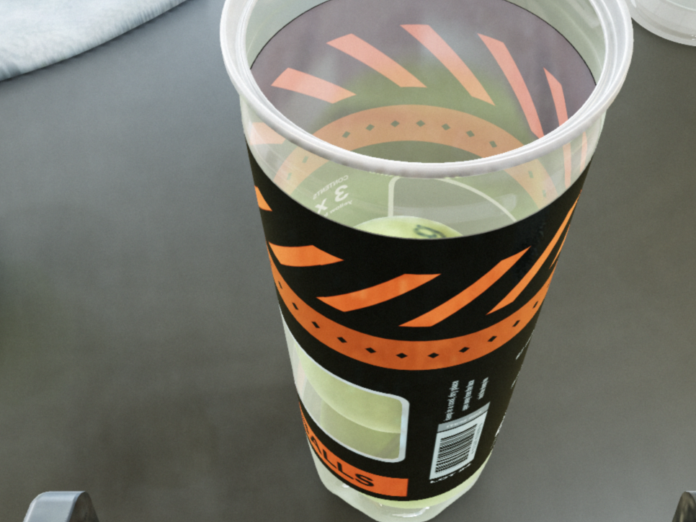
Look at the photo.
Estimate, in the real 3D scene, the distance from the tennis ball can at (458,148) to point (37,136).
29.4 centimetres
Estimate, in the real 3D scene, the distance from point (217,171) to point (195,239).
4.5 centimetres
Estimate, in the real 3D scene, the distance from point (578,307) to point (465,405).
17.2 centimetres
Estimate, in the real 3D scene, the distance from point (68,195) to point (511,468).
26.1 centimetres
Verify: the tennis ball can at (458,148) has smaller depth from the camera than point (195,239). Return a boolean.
true
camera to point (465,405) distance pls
20.3 centimetres
